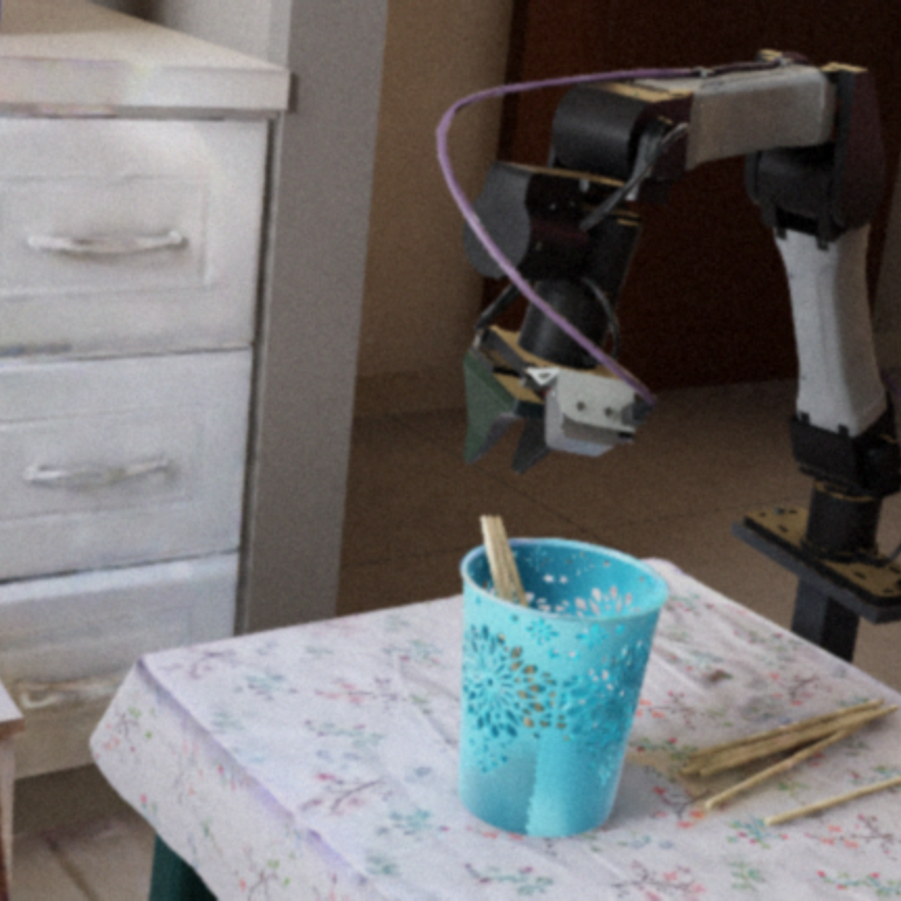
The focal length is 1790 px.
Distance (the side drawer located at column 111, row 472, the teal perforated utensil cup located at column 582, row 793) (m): 0.7
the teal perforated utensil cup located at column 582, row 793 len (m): 0.2
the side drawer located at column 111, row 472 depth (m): 1.7
